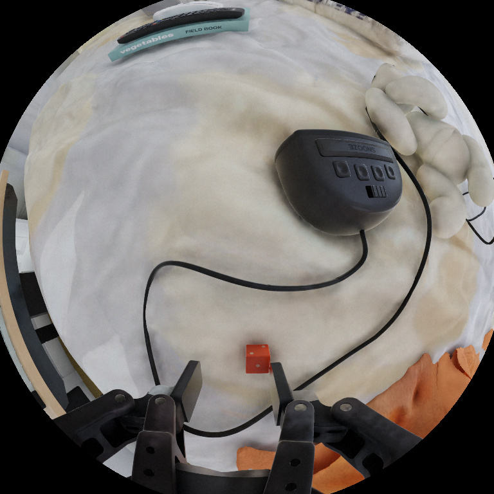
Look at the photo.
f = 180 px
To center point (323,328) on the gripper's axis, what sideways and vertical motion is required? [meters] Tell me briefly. Roughly 0.064 m to the right and 0.021 m up.
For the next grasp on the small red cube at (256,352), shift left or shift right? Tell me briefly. Right for the small red cube at (256,352).
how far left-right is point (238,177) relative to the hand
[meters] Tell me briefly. Estimate: 0.002 m to the right.
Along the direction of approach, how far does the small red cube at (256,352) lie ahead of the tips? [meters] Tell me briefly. Approx. 0.008 m.
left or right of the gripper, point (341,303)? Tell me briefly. I'm going with right.
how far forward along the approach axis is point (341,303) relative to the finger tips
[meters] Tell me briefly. About 0.010 m, forward only.
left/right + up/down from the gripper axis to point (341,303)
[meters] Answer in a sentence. The gripper should go 0.073 m to the right and 0.042 m up.
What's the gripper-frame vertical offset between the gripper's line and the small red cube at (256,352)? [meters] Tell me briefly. 0.012 m up in the tool frame.
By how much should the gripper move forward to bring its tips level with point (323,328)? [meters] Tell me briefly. Close to 0.020 m.
